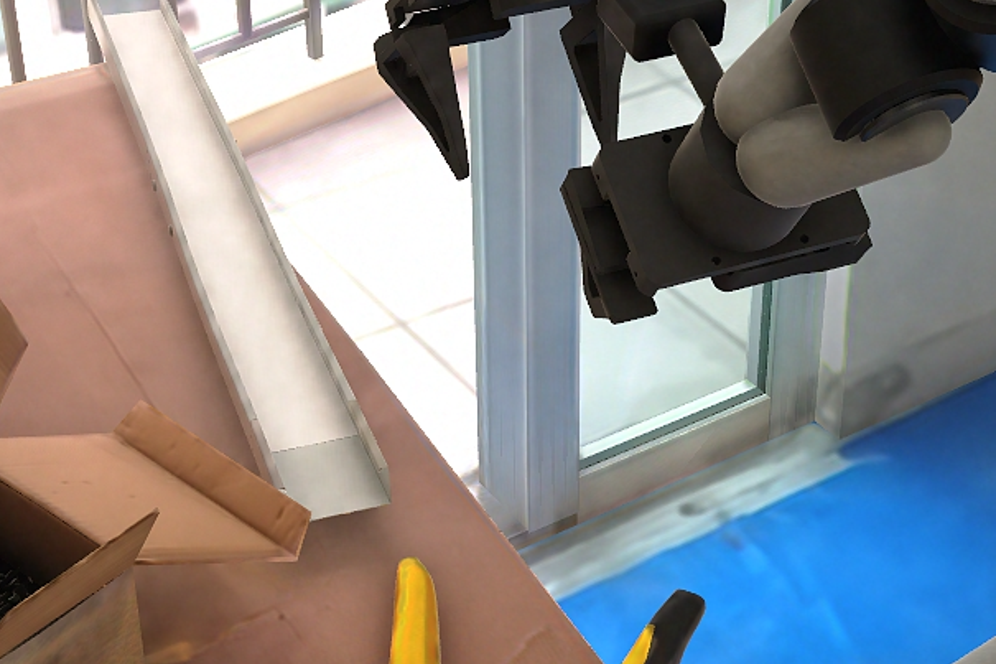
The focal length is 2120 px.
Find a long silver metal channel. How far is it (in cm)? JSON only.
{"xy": [195, 170], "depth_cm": 122.3}
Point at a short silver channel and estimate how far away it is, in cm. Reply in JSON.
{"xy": [341, 467], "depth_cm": 95.1}
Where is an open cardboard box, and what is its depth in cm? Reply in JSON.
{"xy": [196, 511], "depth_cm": 87.9}
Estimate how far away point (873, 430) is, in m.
2.135
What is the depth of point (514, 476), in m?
1.998
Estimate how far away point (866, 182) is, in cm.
79.3
